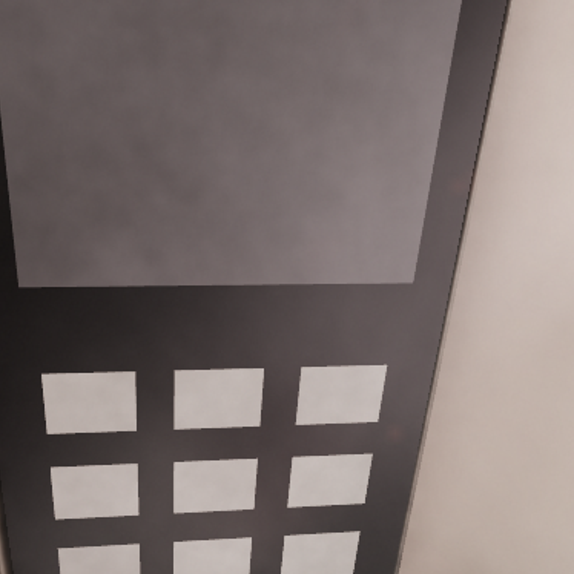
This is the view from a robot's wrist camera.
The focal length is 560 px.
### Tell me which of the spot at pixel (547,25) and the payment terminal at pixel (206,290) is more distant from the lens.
the spot at pixel (547,25)

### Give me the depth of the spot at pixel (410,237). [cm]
roughly 8.9 centimeters

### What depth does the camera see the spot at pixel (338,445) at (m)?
roughly 0.093 meters

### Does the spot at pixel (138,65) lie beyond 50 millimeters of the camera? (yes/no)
yes

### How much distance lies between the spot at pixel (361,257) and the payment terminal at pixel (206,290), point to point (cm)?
roughly 2.3 centimeters

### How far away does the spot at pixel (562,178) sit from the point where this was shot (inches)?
roughly 4.9 inches

